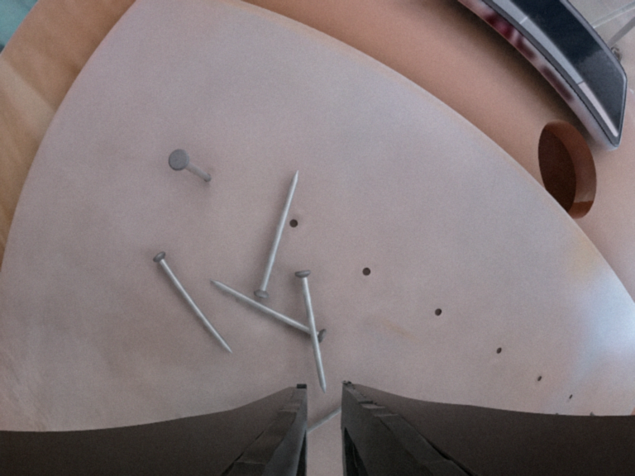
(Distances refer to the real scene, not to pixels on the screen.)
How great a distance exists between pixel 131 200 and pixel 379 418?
9.4 centimetres

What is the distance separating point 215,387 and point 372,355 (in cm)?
5.3

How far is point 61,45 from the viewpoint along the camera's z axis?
92mm

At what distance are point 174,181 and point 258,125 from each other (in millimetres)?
32

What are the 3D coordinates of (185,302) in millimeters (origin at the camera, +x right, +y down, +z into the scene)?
(-42, 20, 85)

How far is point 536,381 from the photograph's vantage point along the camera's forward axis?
0.091 meters

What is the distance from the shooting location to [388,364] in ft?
0.288

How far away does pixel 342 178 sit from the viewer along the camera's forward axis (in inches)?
3.39

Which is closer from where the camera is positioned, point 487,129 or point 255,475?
point 255,475

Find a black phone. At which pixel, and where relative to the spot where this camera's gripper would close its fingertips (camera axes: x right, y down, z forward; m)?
(560,56), offset (0.113, -0.131, 0.015)

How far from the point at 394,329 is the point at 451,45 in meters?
0.118

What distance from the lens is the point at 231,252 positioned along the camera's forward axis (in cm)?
8.5

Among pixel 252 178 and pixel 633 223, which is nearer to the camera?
pixel 252 178

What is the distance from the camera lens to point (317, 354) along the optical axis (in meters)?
0.081

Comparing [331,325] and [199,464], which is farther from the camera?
[331,325]

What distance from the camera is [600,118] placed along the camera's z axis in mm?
88

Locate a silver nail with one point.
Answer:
(309, 316)

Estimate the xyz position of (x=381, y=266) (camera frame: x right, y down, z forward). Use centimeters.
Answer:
(1.9, 0.9, 8.7)

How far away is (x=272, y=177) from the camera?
0.085m
